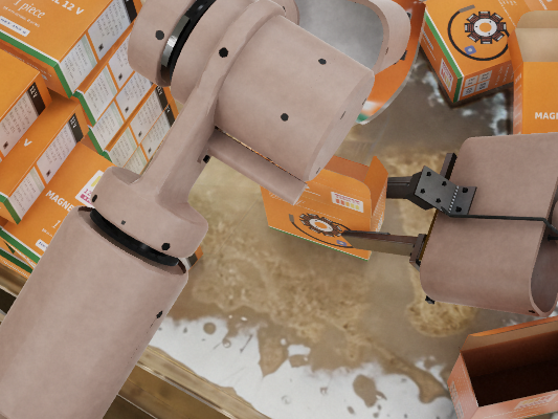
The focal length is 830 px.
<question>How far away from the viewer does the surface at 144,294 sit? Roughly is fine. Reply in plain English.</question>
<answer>Approximately 37 cm.</answer>
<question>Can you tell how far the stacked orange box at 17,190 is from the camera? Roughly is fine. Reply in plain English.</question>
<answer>It's 66 cm away.</answer>
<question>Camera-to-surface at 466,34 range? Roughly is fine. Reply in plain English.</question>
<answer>I'd say 87 cm.</answer>
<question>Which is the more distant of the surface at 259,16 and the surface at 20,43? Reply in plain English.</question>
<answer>Farther: the surface at 20,43</answer>
